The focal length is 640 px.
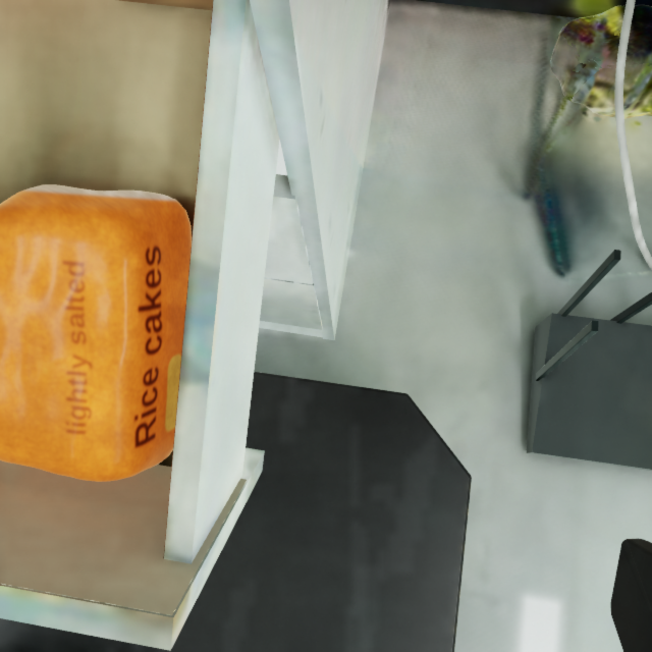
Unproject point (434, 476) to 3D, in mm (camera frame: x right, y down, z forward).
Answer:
(91, 126, 539)

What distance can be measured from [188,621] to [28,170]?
1.206 ft

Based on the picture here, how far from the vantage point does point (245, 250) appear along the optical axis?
31.2cm

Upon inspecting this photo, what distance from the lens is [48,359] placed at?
31.3 centimetres

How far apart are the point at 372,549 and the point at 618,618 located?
45.2cm

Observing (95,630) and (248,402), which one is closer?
(95,630)

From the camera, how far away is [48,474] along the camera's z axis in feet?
1.195

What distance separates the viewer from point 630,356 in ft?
2.434

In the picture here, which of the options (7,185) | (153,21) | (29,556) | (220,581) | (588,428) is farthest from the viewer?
(588,428)

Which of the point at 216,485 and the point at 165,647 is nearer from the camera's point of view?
the point at 165,647

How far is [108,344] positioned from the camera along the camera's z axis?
1.022 ft

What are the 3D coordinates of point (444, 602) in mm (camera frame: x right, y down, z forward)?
(96, 223, 516)

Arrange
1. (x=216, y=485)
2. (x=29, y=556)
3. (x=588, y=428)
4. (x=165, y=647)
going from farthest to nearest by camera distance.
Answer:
(x=588, y=428), (x=216, y=485), (x=29, y=556), (x=165, y=647)

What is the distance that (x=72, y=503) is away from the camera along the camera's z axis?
0.335 meters

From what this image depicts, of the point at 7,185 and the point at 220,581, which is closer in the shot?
the point at 7,185

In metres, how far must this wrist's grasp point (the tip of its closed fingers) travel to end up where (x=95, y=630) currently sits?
0.206

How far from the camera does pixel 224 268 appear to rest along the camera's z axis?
10.95 inches

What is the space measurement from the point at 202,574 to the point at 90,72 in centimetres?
27.4

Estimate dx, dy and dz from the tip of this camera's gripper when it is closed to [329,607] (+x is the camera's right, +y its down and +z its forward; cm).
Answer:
(0.8, 19.0, 42.0)

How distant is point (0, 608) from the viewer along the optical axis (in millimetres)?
265

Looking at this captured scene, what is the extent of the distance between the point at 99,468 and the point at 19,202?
0.141 meters

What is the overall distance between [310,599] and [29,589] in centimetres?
30.2

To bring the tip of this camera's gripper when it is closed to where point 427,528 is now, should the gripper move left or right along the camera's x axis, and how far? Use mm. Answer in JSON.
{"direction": "right", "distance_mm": 89}

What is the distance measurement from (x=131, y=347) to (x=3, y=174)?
14.8cm

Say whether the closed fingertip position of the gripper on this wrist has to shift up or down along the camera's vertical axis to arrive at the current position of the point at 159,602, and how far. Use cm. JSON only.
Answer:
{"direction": "down", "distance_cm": 7.6}

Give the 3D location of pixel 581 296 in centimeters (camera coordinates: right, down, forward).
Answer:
(27.2, -3.1, 68.3)

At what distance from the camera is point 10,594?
0.264 meters
